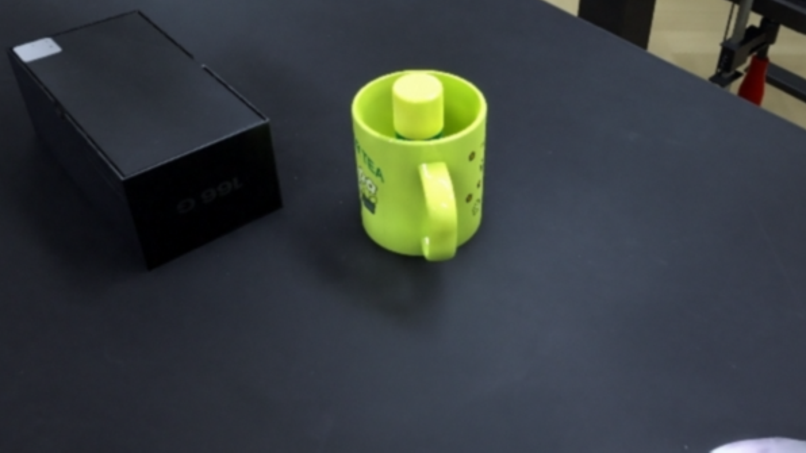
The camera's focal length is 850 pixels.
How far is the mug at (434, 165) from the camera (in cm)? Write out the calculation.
Actual size ≈ 8.2 cm
Edges: (357, 165), (483, 165)
Size in pixels = 483 - 357 = 126 px
Depth = focal length × actual size / size in pixels = 850 × 8.2 / 126 = 55.3 cm
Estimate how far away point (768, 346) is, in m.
0.52
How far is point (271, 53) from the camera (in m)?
0.77
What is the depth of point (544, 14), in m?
0.85
